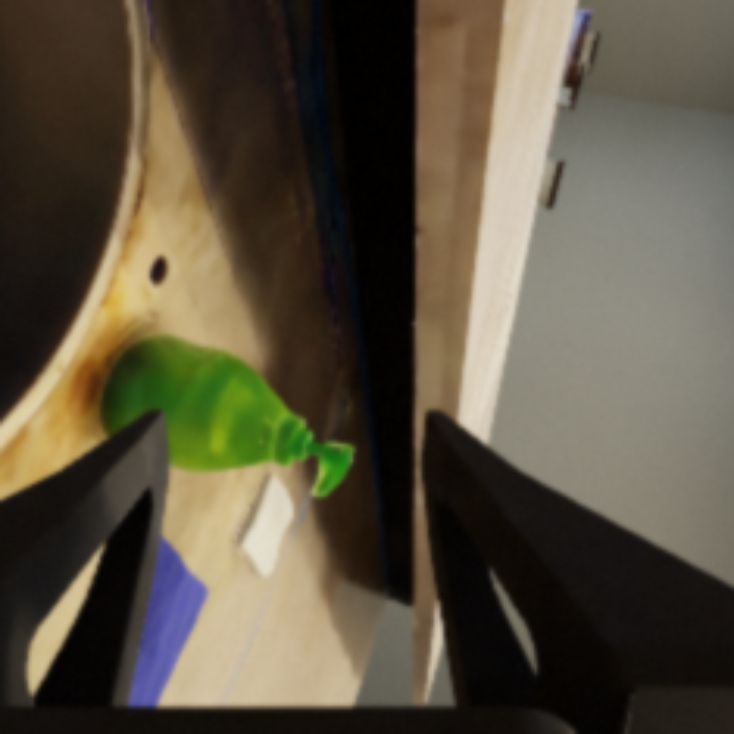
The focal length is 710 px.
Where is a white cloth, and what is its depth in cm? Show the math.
Position in the image: (263, 523)
Endpoints: (250, 565), (281, 483)
Span in the image = √((281 - 250)² + (565 - 483)²) = 88 px
True span ≈ 10.4 cm
Depth = focal length · true span / span in the image = 710 · 10.4 / 88 = 83.9 cm
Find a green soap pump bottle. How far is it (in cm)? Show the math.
Position in the image: (242, 404)
Endpoints: (109, 373), (276, 440)
Span in the image = √((276 - 109)² + (440 - 373)²) = 180 px
True span ≈ 11.9 cm
Depth = focal length · true span / span in the image = 710 · 11.9 / 180 = 46.9 cm
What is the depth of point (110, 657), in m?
0.107
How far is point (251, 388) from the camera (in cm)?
47.4
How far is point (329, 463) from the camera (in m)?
0.458
